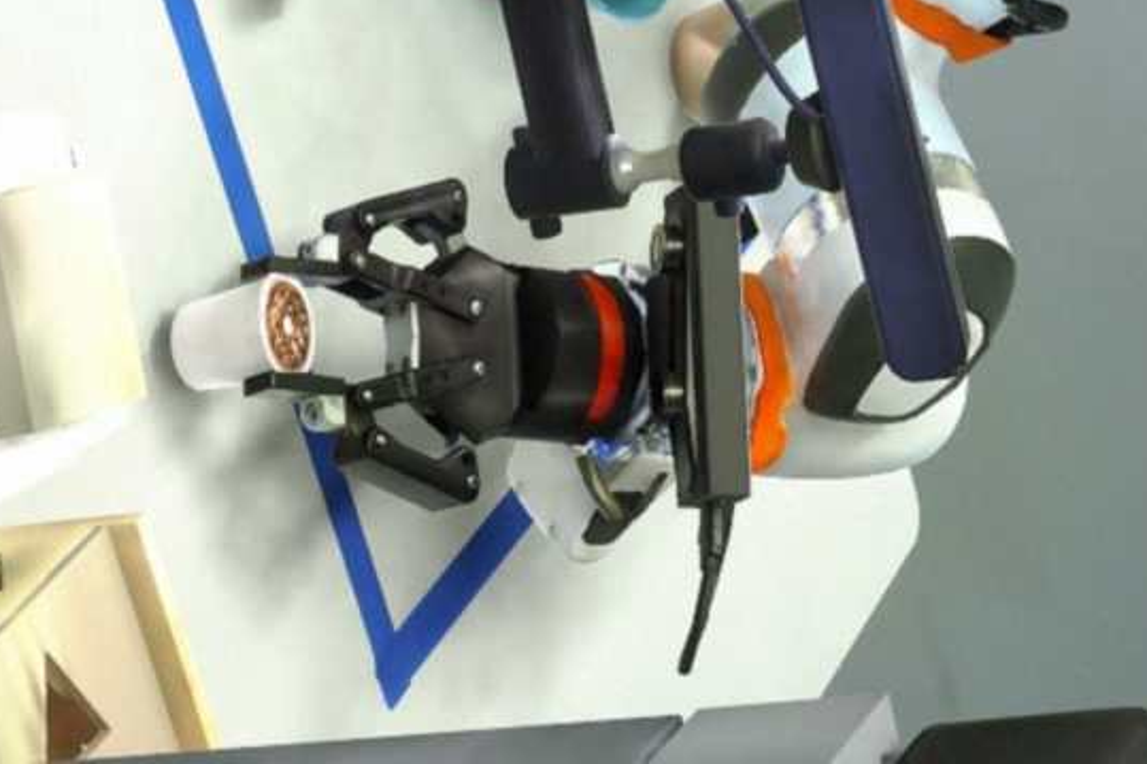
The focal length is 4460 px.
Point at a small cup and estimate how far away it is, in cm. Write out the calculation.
Pixel: (243, 341)
Edge pixels: (170, 345), (312, 317)
Size in the image = √((312 - 170)² + (345 - 317)²) = 145 px
True size ≈ 5.9 cm
Depth = focal length · true size / size in the image = 4460 · 5.9 / 145 = 181.5 cm
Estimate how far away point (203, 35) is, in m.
1.892
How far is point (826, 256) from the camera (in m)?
1.884
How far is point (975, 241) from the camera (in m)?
1.878
